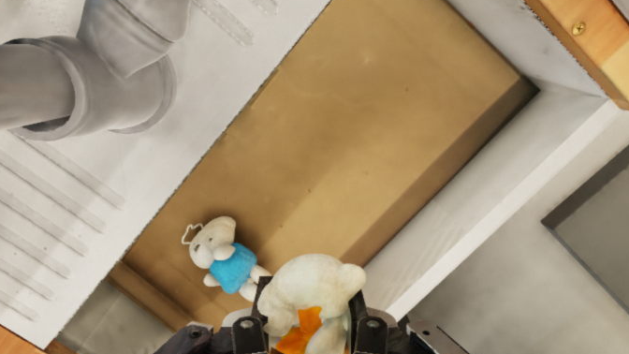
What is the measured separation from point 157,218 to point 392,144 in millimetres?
198

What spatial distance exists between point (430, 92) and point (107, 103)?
221 mm

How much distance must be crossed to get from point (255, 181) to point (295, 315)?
0.515 ft

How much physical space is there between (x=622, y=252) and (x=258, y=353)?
0.972m

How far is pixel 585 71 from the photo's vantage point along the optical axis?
0.728ft

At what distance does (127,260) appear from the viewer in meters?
0.336

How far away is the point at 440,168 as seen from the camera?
0.303 meters

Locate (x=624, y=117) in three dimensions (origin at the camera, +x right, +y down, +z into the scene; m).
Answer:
(0.617, -0.117, 0.819)

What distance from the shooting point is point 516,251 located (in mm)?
886

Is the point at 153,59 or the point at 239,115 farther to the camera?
the point at 239,115

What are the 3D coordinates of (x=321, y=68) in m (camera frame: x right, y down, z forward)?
(0.005, -0.078, 0.295)

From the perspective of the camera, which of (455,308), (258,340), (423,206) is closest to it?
(258,340)

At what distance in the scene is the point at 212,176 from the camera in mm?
316

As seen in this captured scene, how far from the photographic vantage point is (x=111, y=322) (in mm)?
290

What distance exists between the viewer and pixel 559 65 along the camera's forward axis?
238 millimetres

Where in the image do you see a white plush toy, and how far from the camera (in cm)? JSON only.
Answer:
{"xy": [300, 302], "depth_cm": 17.2}

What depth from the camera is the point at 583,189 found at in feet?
2.742

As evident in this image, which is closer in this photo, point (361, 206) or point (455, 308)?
point (361, 206)
